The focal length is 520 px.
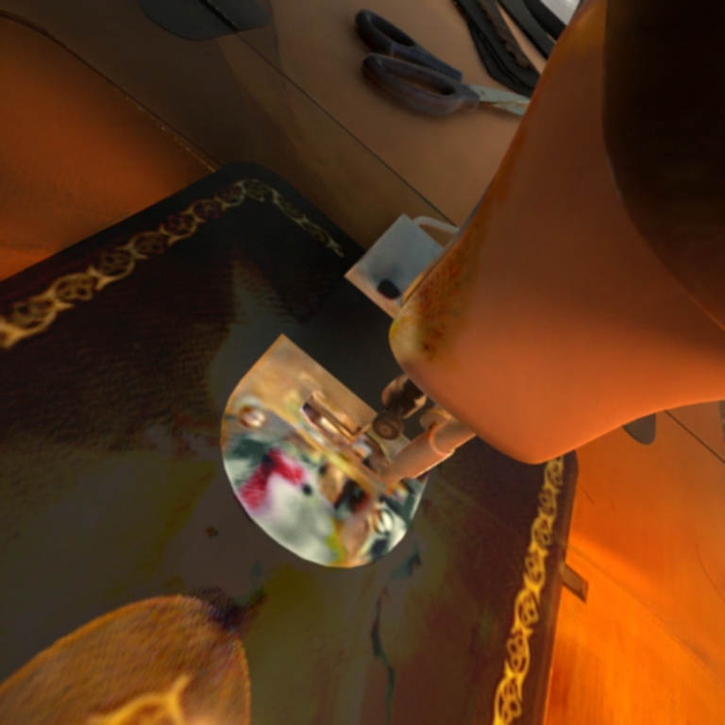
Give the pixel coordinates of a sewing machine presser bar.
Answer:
(446, 427)

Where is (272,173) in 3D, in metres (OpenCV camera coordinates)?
(-0.035, -0.074, 0.204)

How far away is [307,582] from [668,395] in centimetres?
9.2

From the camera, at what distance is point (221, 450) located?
0.133 m

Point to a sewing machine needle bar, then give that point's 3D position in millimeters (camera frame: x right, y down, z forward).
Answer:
[388,424], at (6, 14, 119)

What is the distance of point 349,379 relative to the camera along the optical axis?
0.169 meters

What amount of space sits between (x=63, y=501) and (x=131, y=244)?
0.251 ft

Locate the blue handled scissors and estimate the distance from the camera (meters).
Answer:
(432,83), 0.328 meters

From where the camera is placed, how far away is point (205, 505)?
0.124m

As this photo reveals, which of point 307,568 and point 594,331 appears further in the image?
point 307,568

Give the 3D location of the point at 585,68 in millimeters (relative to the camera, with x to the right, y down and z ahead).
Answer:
(21, -28, 49)

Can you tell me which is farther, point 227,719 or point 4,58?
point 4,58

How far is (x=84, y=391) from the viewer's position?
0.402ft

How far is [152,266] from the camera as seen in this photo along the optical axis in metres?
0.151

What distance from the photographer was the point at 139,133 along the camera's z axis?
0.597ft

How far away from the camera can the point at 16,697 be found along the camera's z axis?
9.0cm

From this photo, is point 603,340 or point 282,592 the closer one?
point 603,340

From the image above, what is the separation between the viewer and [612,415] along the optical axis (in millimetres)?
81

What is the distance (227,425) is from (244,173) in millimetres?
105

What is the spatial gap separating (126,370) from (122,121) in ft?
0.336
